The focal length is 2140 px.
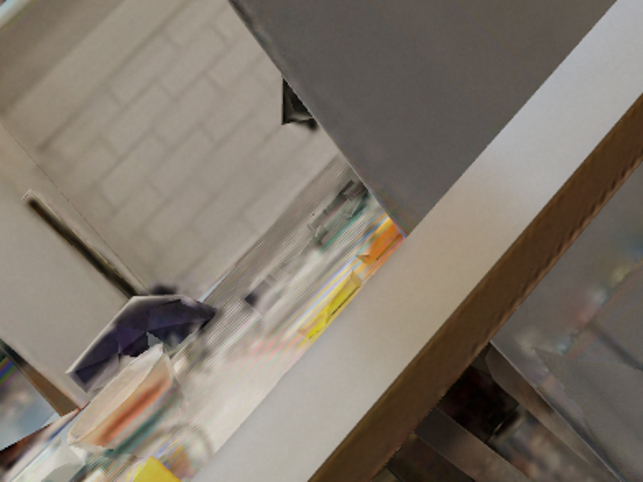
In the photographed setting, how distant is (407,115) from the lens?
1411 millimetres

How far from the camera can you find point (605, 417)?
1496mm

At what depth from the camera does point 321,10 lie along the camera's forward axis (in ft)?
4.53

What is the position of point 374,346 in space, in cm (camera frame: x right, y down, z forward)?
(1.8, 3.6, 74.1)

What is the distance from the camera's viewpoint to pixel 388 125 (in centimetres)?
141.0

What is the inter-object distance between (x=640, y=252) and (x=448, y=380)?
80.0cm

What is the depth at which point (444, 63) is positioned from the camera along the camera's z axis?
4.627 feet

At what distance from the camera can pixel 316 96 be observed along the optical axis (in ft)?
4.59

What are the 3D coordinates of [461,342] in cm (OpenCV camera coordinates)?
(4.5, 3.3, 68.8)

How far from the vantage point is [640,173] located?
4.808 ft

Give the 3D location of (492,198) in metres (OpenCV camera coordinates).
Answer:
(0.062, -0.015, 0.773)

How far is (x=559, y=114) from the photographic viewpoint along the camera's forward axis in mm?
792

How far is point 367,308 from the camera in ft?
2.62
